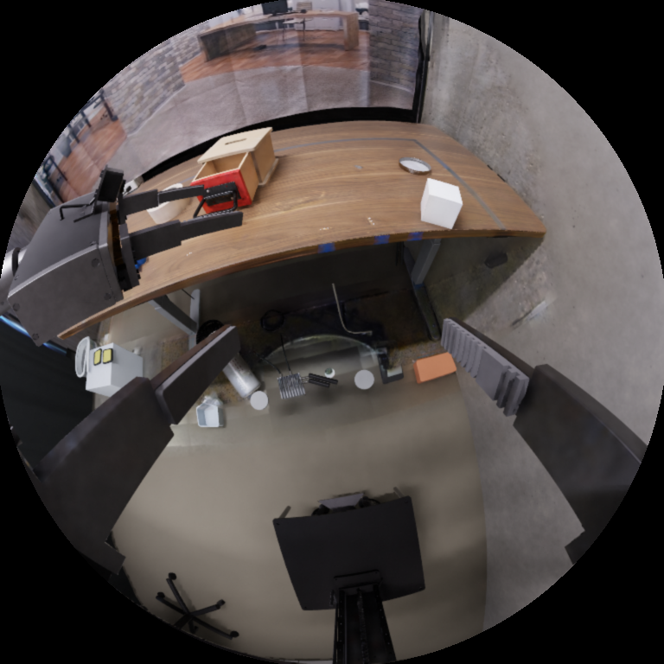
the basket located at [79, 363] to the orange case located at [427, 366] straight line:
2278 millimetres.
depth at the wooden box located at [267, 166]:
458 millimetres.
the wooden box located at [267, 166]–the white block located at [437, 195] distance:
407 millimetres.
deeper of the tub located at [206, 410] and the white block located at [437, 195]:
The tub.
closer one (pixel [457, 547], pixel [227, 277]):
Pixel [457, 547].
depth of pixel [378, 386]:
1125 millimetres.
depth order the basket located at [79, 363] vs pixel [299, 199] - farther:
The basket located at [79, 363].
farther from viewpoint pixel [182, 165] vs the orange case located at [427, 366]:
The orange case located at [427, 366].
